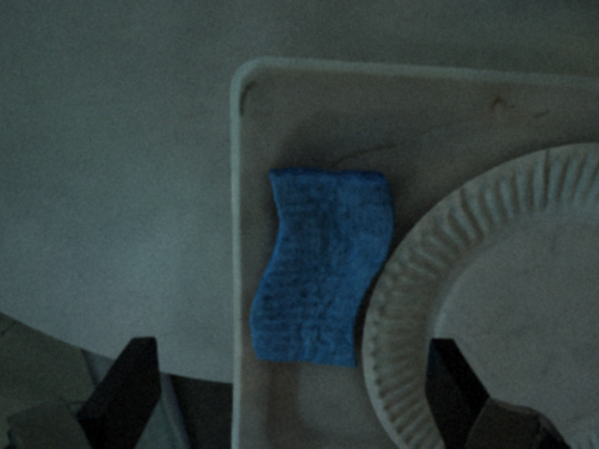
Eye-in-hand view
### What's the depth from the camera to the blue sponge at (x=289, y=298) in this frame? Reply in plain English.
About 23.2 cm.

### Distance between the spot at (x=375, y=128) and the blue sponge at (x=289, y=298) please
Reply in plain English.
My estimate is 9.9 cm.

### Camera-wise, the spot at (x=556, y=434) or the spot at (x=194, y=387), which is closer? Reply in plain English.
The spot at (x=556, y=434) is in front.

